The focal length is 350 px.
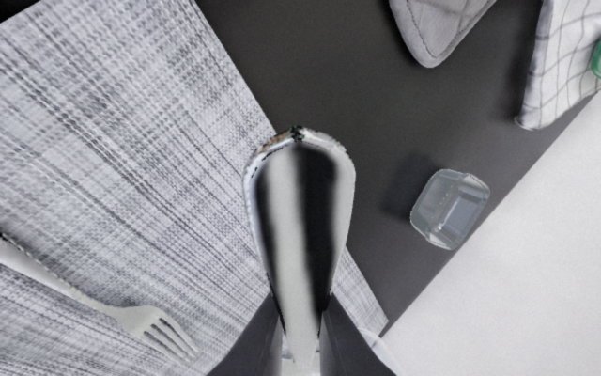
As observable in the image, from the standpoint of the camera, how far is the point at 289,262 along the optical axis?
0.05 m

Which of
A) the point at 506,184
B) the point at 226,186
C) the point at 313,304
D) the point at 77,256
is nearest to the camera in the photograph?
the point at 313,304

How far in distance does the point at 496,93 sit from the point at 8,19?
396mm

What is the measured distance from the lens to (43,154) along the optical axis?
0.16m

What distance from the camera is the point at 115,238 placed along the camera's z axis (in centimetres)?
19.9

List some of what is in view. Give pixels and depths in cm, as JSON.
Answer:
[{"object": "silver spoon", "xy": [300, 218], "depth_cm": 4.5}, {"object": "clear container", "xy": [447, 194], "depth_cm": 33.5}, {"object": "silver fork", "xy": [136, 315], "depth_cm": 22.5}]

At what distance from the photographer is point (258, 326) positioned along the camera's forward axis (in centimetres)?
6.3

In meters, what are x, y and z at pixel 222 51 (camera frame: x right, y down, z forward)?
(-0.042, -0.074, 0.188)

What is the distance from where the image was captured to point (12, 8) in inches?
5.46

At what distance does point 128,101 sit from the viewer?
0.559 ft

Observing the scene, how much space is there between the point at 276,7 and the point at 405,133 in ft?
0.54

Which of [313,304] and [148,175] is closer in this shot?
[313,304]

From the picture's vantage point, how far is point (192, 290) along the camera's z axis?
247mm

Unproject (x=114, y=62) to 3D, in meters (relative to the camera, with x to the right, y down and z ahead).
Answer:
(-0.086, -0.058, 0.160)

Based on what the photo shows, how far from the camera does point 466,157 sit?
387mm

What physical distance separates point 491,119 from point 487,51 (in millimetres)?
85

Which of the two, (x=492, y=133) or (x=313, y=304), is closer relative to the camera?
(x=313, y=304)

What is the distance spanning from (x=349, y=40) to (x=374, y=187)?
133mm
